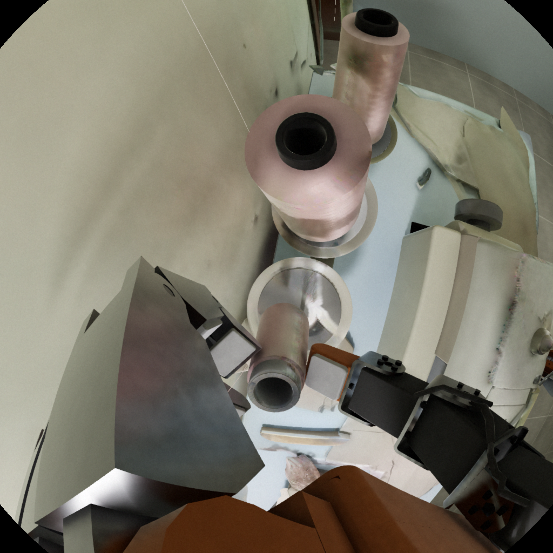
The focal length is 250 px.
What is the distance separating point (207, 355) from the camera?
0.174ft

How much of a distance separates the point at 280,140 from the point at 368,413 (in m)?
0.158

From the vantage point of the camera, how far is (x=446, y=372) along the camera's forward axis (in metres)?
0.213

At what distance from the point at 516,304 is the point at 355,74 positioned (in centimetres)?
26.0

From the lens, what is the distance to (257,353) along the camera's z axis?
14.4cm

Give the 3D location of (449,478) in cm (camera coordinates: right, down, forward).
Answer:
(7.5, 8.7, 6.2)

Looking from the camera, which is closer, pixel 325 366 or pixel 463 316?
pixel 325 366

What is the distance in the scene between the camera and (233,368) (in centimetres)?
13.2

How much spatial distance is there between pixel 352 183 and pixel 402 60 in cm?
14.3

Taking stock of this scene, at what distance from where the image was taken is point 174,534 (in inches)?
0.40

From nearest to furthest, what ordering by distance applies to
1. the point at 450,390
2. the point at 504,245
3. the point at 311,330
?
the point at 450,390, the point at 504,245, the point at 311,330

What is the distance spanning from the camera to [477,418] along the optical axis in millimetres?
68

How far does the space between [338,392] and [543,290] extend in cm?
24.0

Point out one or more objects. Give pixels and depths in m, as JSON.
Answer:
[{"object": "large pink thread cone", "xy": [382, 56], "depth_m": 0.125}, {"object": "thin pink thread cone", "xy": [284, 327], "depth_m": 0.171}]

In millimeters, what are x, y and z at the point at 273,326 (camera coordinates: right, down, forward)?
(-2, 36, 174)

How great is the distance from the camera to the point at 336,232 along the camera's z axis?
23.3cm

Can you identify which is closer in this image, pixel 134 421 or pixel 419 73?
pixel 134 421

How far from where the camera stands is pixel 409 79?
0.983 metres
